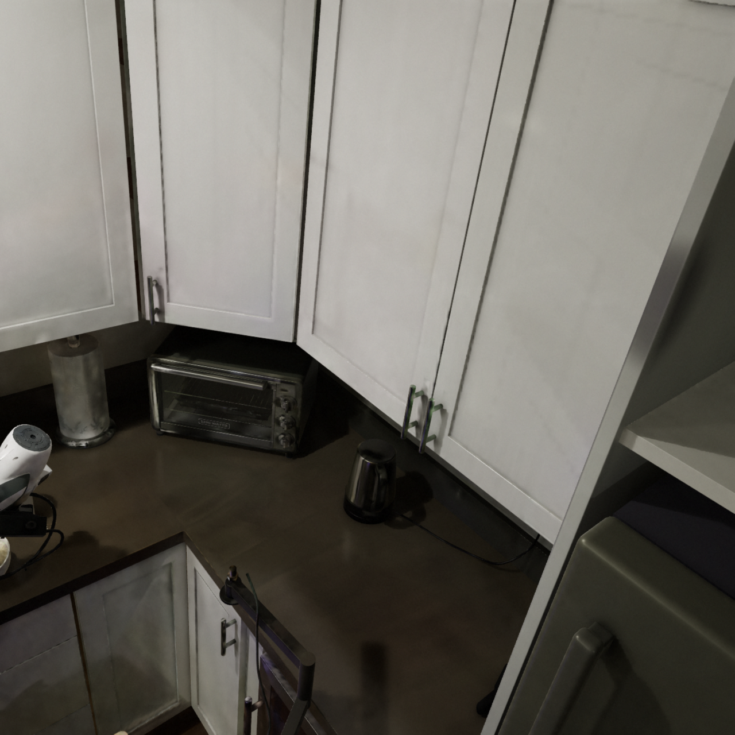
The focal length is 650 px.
Measured in 3D, the distance from the paper towel roll located at (81, 407) to the cabinet door located at (214, 164) is 0.81 m.
The cabinet door located at (214, 164) appears at a camera distance of 1.42 m.
Seen from the camera, the paper towel roll located at (81, 407) lies at a depth of 1.79 m.
The z-distance from the camera to the steel electric kettle located at (371, 517) is 1.73 m.
The 3D distance between the spot at (221, 433) and the steel electric kettle located at (371, 517) comes to 0.51 m.
Measured from the camera, the spot at (223, 633) is 1.53 m away.
Between the spot at (330, 269) and the spot at (221, 433), the greater distance from the camera belongs to the spot at (221, 433).
Along the camera's viewing axis, the spot at (216, 436) is 1.91 m out.
